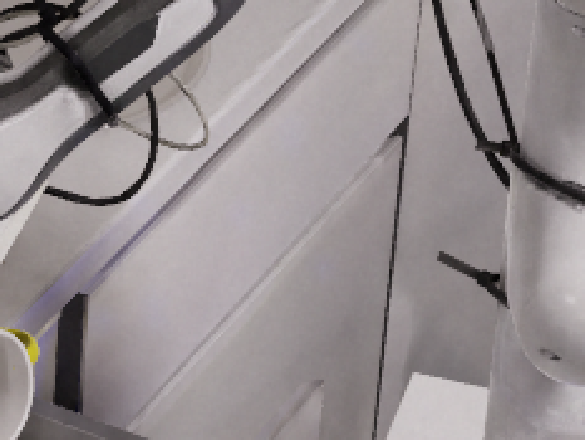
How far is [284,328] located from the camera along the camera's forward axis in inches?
143.02

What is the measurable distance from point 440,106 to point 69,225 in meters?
0.71

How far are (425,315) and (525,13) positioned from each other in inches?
11.50

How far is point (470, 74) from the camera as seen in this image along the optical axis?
12.687 feet

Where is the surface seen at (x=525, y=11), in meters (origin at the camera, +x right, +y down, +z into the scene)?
(0.214, -0.191, 3.957)

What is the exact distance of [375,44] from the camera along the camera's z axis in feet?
11.84

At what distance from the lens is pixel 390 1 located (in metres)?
3.61

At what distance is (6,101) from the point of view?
8.315 feet

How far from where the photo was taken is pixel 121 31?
2537mm

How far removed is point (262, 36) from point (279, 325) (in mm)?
309

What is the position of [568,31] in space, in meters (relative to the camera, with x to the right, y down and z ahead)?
(0.173, -0.118, 2.694)

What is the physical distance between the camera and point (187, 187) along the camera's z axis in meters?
3.32

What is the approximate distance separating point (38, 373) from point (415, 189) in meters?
0.69

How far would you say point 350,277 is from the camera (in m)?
3.75

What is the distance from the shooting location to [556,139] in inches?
107.52

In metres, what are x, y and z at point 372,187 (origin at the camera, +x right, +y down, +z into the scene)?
(0.070, -0.028, 3.728)

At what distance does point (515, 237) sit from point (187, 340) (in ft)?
2.28

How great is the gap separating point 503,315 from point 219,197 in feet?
1.76
